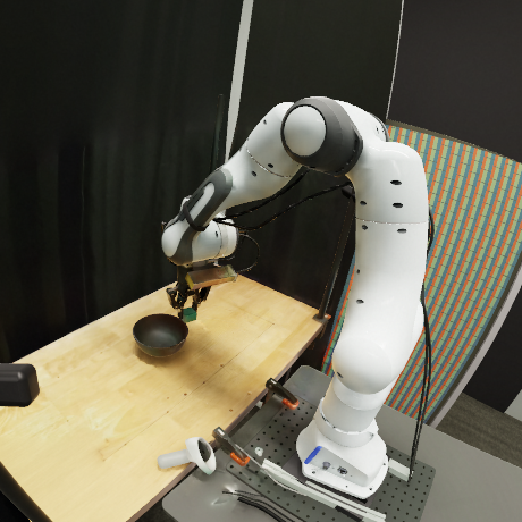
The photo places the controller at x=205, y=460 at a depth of 0.638 m.
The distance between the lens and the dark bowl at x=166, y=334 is 1.015 m.
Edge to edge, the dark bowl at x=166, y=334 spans 0.166 m.
